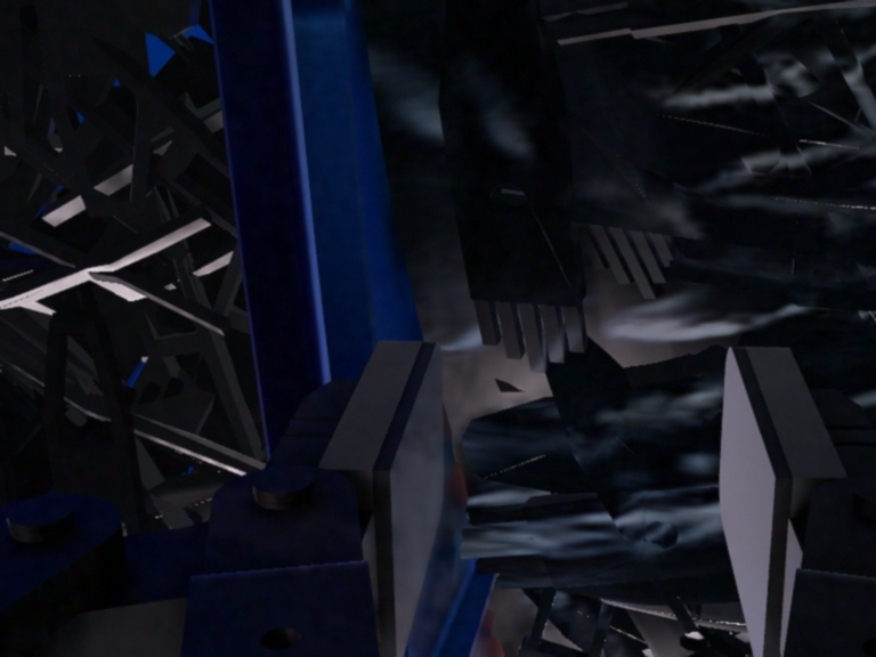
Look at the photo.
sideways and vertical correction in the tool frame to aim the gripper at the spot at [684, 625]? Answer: 23 mm to the right / 107 mm down
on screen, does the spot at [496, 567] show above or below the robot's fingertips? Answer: below
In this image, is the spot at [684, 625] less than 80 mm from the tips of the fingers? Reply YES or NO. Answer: NO
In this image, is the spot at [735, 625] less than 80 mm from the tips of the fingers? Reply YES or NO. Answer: NO
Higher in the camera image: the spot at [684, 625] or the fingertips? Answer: the fingertips
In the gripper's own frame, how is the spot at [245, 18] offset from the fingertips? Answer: 47 mm to the left / 41 mm up / 51 mm forward
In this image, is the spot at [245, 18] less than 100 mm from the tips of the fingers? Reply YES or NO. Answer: YES
